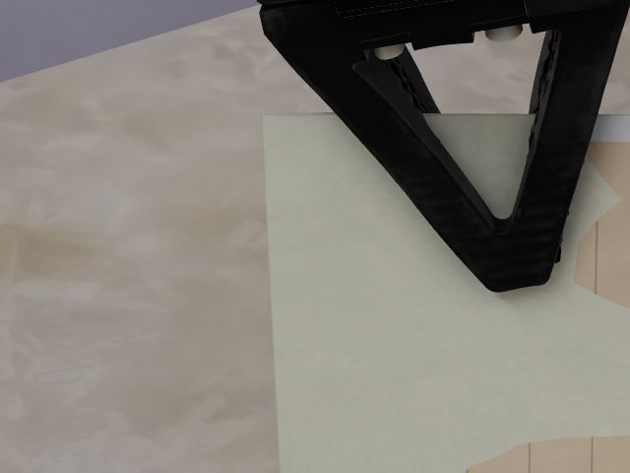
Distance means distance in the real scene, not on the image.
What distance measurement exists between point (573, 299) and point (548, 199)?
29 millimetres

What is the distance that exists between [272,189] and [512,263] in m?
0.049

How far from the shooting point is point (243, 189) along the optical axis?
76.8 cm

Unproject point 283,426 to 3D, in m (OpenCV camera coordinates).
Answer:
(-0.007, 0.039, 0.504)

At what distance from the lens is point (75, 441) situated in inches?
26.21

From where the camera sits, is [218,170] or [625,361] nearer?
[625,361]

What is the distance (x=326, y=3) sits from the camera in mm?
432

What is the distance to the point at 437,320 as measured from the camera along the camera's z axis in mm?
490

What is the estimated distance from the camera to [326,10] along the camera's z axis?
43.2 centimetres

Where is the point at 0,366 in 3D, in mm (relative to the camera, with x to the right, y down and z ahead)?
(-89, 37, 694)

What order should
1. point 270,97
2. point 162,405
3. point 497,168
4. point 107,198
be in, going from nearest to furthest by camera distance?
point 497,168
point 162,405
point 107,198
point 270,97

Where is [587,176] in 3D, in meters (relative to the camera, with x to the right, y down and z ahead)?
(0.053, -0.012, 0.472)

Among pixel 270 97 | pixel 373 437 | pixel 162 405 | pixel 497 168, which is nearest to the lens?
pixel 497 168

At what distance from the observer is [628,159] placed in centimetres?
46.9

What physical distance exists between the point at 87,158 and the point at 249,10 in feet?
0.355

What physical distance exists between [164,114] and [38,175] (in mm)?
53

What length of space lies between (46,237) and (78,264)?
18 millimetres

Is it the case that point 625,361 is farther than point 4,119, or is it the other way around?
point 4,119

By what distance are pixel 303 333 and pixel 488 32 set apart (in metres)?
0.087

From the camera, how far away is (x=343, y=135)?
0.471 m

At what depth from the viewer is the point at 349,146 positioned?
472mm

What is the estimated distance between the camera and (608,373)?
49.2cm
